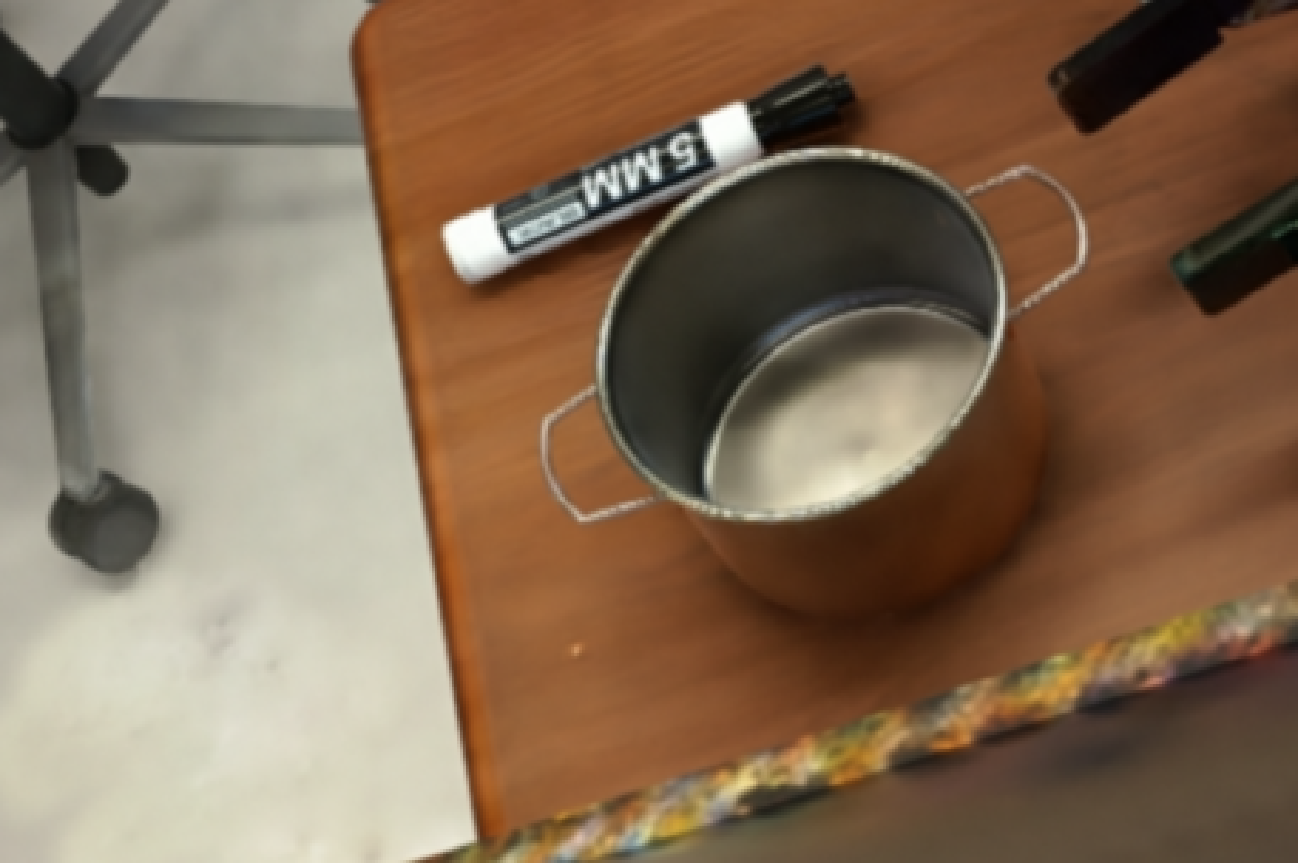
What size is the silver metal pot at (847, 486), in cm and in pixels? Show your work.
Actual size ~ 10.8 cm
Edges: (599, 325), (1047, 415)
Apparent size = sqrt((1047 - 599)**2 + (415 - 325)**2) = 457 px
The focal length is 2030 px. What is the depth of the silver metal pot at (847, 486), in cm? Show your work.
Depth = focal length * actual size / apparent size = 2030 * 10.8 / 457 = 48.0 cm
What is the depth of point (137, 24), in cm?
170.3
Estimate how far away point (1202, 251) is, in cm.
42.3
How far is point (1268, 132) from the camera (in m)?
0.511
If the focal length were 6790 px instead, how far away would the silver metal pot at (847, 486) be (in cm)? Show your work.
Depth = focal length * actual size / apparent size = 6790 * 10.8 / 457 = 160.5 cm
